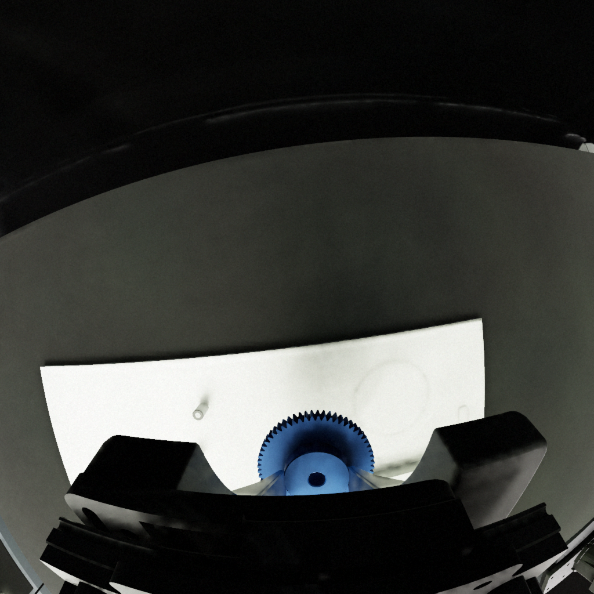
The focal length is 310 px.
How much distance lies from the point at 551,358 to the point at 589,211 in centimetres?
20.5

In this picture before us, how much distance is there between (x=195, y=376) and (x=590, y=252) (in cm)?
45.0

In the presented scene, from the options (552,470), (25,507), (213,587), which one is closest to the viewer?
(213,587)

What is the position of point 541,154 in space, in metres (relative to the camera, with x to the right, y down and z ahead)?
(0.285, -0.166, 0.250)

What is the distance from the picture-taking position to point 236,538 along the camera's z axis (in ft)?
0.11

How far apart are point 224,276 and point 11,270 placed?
224 millimetres

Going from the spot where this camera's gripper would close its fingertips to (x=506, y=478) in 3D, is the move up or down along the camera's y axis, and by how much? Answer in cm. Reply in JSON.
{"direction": "up", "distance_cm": 6.0}

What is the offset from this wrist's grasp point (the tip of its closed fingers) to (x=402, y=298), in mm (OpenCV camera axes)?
(73, -90, 89)

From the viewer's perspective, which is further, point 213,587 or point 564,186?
point 564,186

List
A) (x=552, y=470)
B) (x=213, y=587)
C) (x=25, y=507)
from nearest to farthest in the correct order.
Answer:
(x=213, y=587) → (x=25, y=507) → (x=552, y=470)

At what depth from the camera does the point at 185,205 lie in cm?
22.0

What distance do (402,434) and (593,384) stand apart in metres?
0.29

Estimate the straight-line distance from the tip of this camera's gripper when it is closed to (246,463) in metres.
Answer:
0.09

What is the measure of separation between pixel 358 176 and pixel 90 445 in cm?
31.8

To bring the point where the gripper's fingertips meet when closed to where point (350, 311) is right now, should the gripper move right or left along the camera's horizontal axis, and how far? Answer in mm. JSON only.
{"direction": "right", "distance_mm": 31}

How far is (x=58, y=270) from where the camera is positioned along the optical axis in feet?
0.69

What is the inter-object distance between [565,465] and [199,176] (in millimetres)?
515

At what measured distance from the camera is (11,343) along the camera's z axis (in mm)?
201

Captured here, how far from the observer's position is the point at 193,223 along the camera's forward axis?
0.720 ft

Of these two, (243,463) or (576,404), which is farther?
(576,404)

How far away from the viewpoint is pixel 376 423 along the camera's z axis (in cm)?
21.6

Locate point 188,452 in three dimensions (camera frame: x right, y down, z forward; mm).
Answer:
(-18, 26, 44)

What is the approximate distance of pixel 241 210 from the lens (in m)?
0.22

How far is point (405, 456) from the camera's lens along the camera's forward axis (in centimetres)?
21.6

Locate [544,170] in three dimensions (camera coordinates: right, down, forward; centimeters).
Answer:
(28.4, -14.5, 24.9)

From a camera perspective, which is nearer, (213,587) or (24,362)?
(213,587)

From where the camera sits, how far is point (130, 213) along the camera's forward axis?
21.6 centimetres
